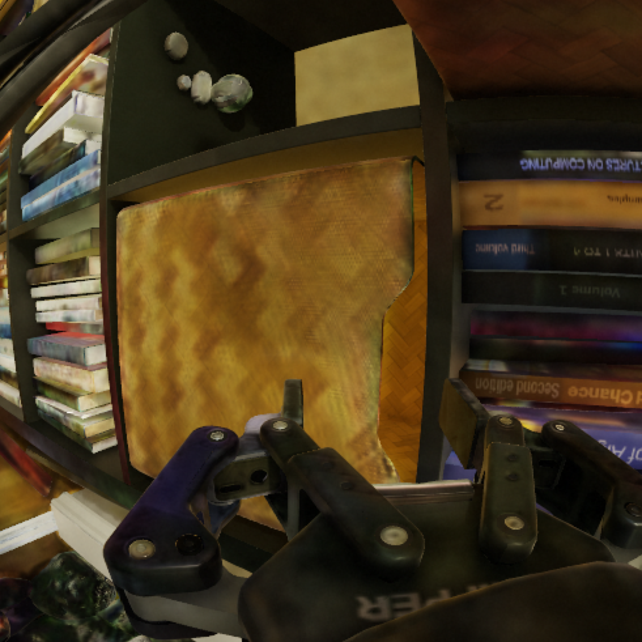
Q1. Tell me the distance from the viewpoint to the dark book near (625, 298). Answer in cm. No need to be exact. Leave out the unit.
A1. 21

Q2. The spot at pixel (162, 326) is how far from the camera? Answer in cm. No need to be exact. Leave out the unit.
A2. 37

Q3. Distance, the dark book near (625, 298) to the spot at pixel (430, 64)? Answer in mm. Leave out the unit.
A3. 186

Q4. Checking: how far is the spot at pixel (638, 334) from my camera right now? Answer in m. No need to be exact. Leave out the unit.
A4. 0.24

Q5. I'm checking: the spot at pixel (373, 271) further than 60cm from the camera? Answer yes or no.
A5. No.

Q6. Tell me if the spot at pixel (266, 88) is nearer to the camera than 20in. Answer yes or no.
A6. No.

